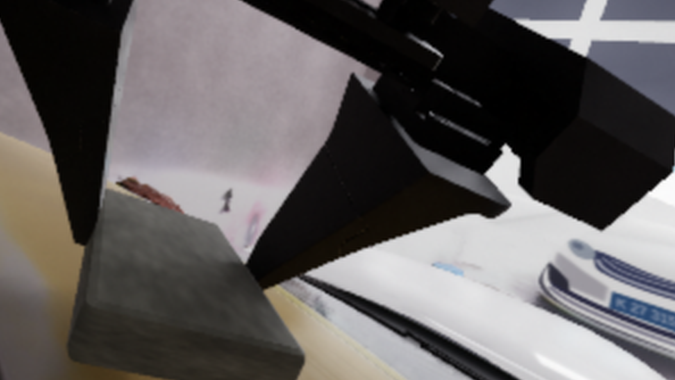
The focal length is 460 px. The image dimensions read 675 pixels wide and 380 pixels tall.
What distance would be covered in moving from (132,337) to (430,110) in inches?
3.42

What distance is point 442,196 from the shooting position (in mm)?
112

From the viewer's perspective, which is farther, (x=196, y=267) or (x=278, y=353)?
(x=196, y=267)

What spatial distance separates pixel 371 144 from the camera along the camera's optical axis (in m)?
0.126

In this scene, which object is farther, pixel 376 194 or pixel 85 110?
pixel 376 194

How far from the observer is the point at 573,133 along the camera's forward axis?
0.355 feet

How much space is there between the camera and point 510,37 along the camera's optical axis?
130 millimetres

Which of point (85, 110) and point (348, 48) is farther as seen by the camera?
point (348, 48)

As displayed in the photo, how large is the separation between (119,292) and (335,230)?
0.056 m

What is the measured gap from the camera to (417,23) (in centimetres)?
11.3

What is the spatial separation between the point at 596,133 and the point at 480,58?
3.0cm

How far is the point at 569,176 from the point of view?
0.377 feet

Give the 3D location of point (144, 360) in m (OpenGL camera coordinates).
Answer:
(-0.038, -0.034, -0.084)

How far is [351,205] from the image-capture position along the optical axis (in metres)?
0.120

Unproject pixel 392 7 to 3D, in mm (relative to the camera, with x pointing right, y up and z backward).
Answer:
(11, 40, -114)

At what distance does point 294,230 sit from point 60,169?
66 mm

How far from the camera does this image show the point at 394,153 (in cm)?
11.7
